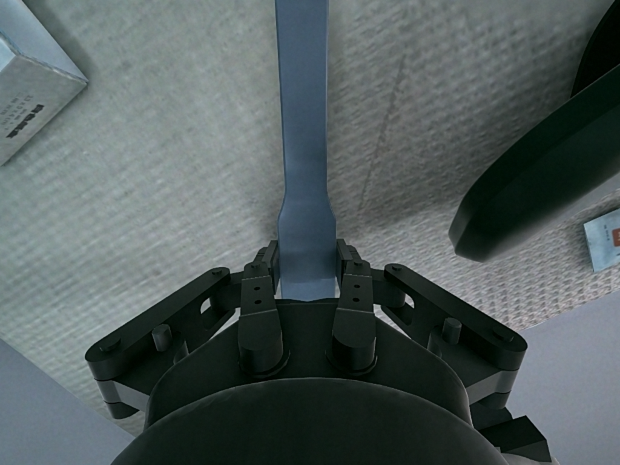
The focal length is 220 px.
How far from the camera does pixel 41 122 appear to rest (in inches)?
5.88

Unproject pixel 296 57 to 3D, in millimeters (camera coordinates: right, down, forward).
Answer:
(-6, -83, 105)

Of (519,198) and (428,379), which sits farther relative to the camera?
(519,198)

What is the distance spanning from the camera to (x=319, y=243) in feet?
0.473

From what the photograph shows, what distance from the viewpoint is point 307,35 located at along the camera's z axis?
102 millimetres

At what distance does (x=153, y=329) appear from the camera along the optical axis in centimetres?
7.6

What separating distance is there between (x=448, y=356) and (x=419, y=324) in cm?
2.2

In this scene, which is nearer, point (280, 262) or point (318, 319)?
point (318, 319)

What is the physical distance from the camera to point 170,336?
77mm

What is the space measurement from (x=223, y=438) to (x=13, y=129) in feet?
0.757

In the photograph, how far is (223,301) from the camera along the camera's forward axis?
0.365ft

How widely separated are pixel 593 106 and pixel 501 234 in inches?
2.02

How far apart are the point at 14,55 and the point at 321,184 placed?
0.164m

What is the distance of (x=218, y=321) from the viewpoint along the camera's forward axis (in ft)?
0.350

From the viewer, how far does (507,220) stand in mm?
91

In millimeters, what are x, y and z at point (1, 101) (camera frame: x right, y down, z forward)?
(-170, -72, 123)

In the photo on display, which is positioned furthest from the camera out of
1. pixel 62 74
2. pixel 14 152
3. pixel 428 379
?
pixel 14 152
